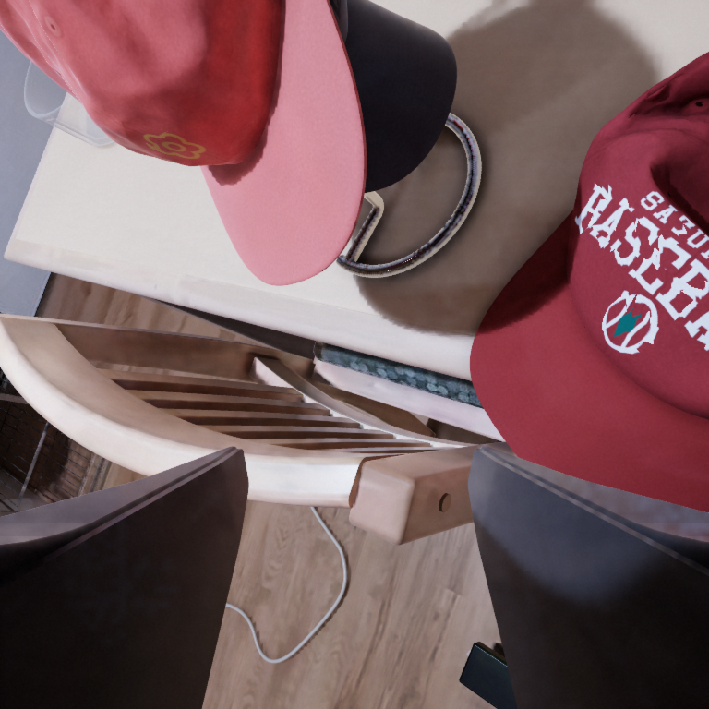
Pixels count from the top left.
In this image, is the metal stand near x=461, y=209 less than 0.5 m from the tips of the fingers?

yes

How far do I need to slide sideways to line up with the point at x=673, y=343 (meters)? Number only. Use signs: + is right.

+0.143

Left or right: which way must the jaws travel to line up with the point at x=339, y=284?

left

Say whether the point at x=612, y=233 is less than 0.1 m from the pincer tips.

no

